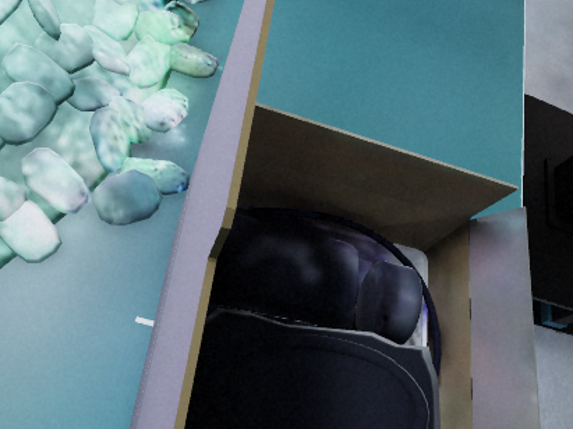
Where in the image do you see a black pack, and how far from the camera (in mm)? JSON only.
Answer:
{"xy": [261, 401], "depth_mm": 257}

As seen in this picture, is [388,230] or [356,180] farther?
[388,230]

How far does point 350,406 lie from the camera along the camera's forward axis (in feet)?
0.878

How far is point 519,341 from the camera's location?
281 mm

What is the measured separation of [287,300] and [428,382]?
0.297ft

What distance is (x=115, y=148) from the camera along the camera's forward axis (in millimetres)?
406

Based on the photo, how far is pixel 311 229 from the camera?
354 millimetres

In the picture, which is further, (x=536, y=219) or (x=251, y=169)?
(x=536, y=219)

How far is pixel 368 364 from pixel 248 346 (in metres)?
0.063

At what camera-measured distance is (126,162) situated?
40.9 centimetres

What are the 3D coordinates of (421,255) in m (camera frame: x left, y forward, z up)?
(-0.091, 0.367, -0.028)

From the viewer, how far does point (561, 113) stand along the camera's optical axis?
1.300 m

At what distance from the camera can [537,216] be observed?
1.133m

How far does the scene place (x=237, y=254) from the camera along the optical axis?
32.0cm

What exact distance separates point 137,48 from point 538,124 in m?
1.080

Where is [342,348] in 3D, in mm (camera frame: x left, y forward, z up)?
(-28, 278, -69)

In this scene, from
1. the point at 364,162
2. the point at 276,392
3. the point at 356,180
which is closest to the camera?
the point at 276,392

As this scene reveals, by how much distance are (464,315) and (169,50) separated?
303mm
